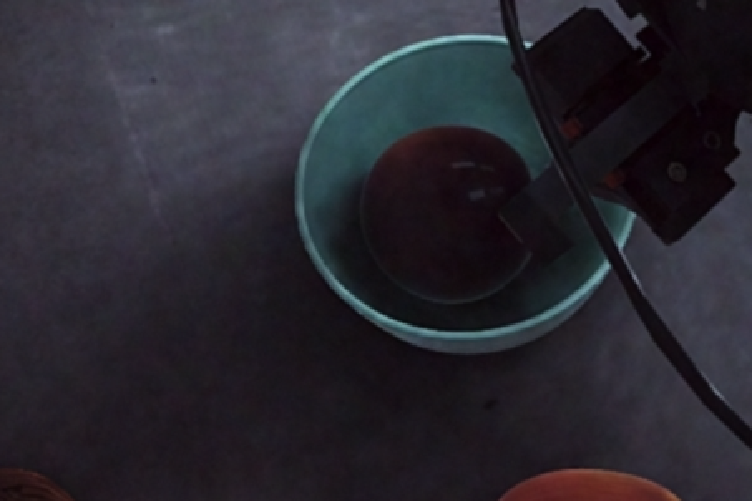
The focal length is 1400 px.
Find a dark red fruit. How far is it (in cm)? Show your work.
Pixel: (452, 186)
Edges: (442, 301), (450, 124)
Span in the image = √((450 − 442)² + (301 − 124)²) = 177 px
Physical span ≈ 6.2 cm
Depth = focal length × physical span ÷ span in the image = 1400 × 6.2 ÷ 177 = 49.0 cm
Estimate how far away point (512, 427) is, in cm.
50.1
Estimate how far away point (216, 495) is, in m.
0.49
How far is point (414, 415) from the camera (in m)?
0.51
